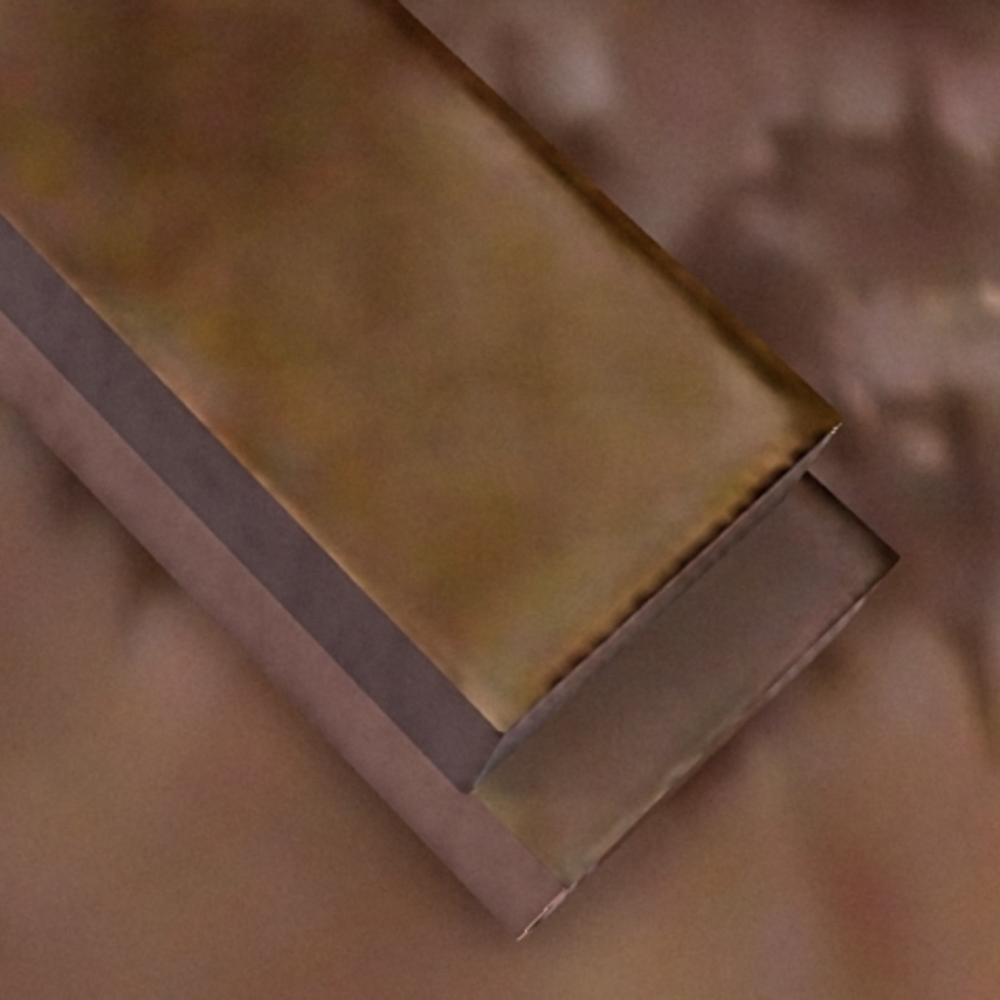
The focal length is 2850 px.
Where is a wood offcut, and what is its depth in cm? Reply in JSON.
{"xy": [505, 442], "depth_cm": 29.4}
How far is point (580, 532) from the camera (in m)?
0.291
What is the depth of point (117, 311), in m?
0.293
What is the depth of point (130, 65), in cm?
30.6
